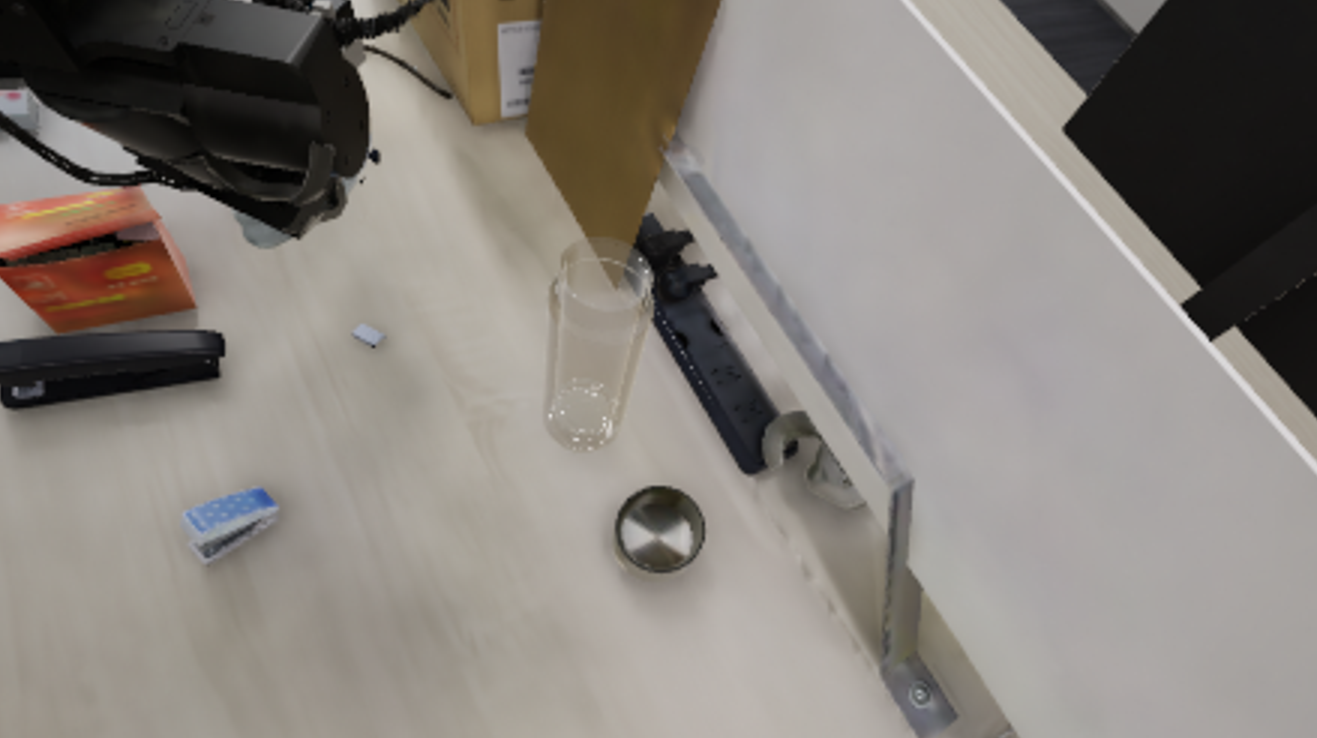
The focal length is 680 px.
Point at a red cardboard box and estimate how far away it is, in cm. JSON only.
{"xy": [22, 223], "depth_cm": 46.0}
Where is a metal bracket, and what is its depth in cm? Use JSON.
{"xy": [910, 673], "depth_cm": 57.7}
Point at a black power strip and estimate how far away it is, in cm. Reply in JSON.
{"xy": [700, 346], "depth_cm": 65.3}
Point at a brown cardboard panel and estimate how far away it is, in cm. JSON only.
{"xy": [625, 13], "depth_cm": 53.0}
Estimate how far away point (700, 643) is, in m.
0.54
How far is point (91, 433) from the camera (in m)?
0.49
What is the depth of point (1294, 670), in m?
0.30
